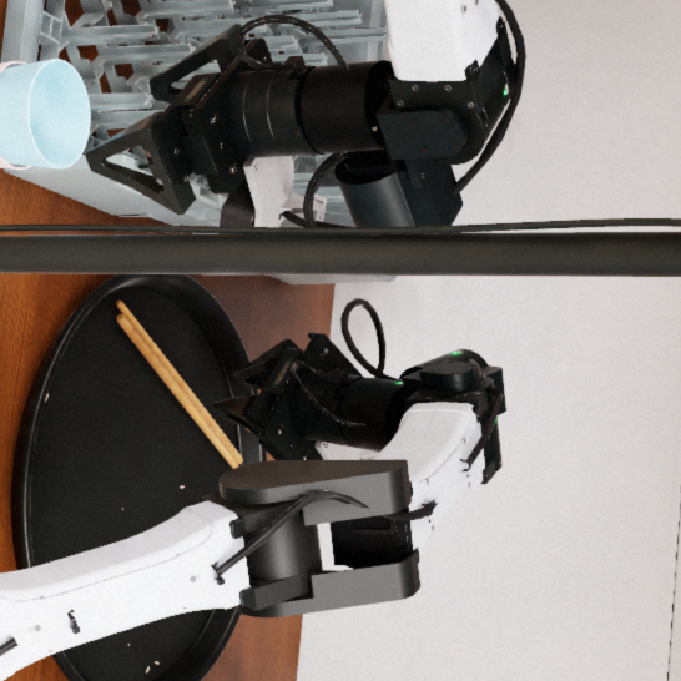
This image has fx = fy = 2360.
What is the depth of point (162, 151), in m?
1.521
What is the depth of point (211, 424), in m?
2.023
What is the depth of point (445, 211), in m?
1.540
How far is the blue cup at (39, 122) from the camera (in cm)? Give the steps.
Actual size: about 7.2 cm
Opposite edges: (39, 61), (39, 166)
Size in the image = 166 - 61 = 105 px
Depth = focal length * actual size / size in the image = 2360 * 7.2 / 105 = 161.8 cm
